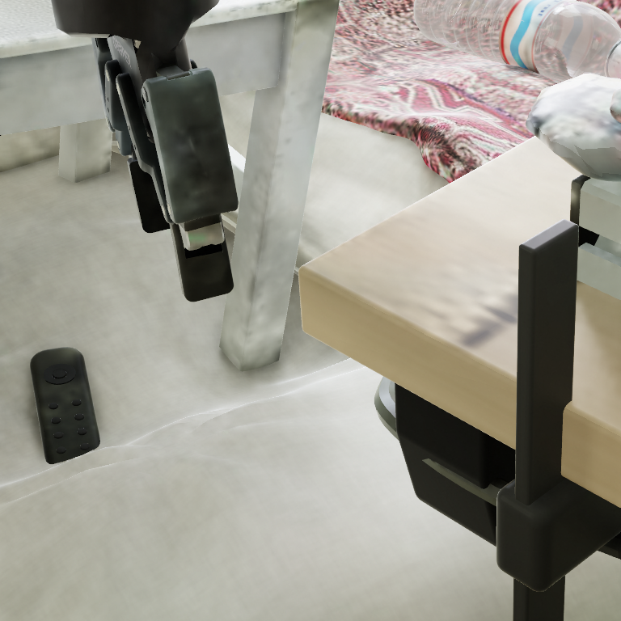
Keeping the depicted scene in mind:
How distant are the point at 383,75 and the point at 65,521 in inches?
18.41

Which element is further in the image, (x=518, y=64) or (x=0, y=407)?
(x=518, y=64)

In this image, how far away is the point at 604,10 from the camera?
1256mm

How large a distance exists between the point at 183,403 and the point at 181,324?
3.54 inches

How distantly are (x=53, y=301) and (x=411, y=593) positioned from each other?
0.378 metres

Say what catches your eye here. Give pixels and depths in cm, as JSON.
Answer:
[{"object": "black remote", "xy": [68, 422], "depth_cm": 104.6}]

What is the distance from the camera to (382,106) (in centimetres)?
116.9

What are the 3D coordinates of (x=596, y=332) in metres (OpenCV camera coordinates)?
(0.087, 0.007, 0.516)

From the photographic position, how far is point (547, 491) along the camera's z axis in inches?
19.65

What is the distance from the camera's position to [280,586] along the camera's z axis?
2.848 ft

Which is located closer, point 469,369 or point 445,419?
point 469,369

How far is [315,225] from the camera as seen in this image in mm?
1137

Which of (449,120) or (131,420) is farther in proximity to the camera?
(449,120)

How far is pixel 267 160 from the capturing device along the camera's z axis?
1.033 meters

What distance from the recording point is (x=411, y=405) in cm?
57.3

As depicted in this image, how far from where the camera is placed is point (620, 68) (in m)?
1.175

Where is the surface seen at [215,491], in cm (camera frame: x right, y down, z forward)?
(-5.1, 9.8, 91.2)

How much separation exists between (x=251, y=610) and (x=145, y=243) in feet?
1.292
